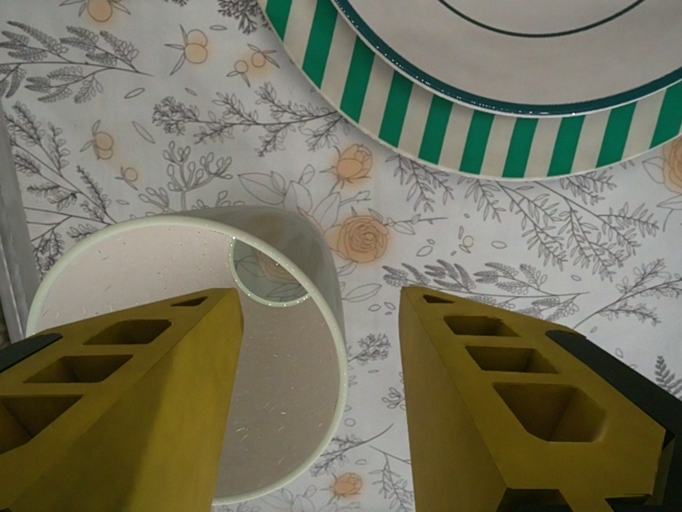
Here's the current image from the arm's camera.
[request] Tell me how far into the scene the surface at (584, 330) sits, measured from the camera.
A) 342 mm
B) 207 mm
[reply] B
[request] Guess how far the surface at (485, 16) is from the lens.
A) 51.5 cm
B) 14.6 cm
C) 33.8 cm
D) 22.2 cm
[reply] B
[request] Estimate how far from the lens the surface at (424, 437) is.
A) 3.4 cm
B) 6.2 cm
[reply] B
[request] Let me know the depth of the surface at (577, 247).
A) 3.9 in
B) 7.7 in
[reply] B
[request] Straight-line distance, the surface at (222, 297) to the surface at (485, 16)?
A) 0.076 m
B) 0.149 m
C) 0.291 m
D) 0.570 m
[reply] B
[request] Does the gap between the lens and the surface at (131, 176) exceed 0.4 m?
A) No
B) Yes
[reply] A
